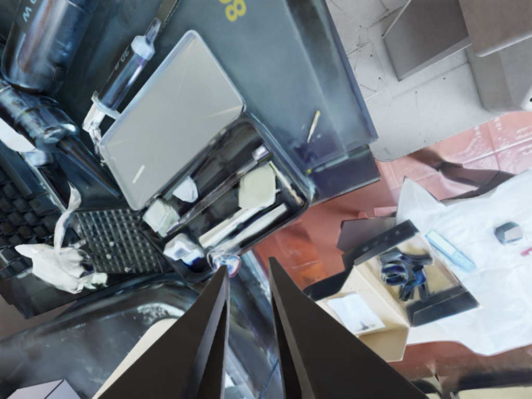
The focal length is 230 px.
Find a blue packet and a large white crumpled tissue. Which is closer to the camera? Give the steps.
Blue packet: at (450, 250), depth ≈ 51.4 cm
Large white crumpled tissue: at (64, 274), depth ≈ 28.2 cm
Depths: 28.2 < 51.4
Answer: large white crumpled tissue
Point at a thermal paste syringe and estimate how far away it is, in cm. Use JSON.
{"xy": [106, 105], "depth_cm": 22.9}
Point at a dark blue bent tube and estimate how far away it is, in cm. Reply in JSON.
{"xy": [404, 294], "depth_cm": 54.9}
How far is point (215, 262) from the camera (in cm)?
21.1
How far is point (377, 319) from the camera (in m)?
0.568
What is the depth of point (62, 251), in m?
0.277
